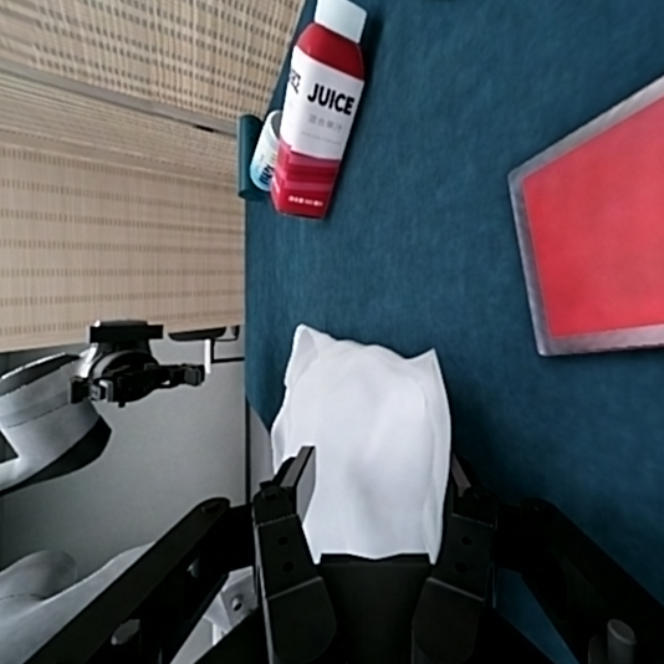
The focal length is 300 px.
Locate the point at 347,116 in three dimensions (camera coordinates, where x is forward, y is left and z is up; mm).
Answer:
(262, -18, 210)

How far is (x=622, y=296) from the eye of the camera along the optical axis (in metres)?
0.085

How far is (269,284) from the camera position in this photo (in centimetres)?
66.2

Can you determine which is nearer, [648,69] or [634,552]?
[648,69]

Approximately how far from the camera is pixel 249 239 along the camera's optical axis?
0.910 m

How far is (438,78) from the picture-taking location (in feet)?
0.541

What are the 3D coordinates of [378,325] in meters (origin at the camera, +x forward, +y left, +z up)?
(0.252, -0.044, 0.011)

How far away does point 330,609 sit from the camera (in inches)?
2.70

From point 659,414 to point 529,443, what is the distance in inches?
2.11

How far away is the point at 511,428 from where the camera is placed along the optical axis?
140mm

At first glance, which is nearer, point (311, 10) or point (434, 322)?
point (434, 322)

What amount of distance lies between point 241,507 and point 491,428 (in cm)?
12.0

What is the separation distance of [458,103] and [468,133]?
2.3 centimetres

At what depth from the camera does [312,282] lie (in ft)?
1.322

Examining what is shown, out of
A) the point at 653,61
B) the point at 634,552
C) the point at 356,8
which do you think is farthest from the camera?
the point at 356,8

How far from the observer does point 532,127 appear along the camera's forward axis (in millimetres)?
114

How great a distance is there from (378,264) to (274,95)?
0.563m

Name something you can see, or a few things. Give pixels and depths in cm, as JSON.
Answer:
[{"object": "juice bottle", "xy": [307, 175], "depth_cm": 30.1}]
